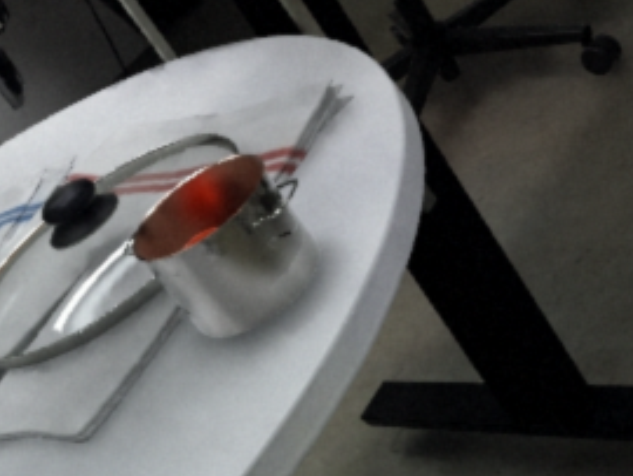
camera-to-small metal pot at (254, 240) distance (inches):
28
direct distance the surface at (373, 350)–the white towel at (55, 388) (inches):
48
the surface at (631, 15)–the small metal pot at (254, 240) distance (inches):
72
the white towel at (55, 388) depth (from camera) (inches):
32
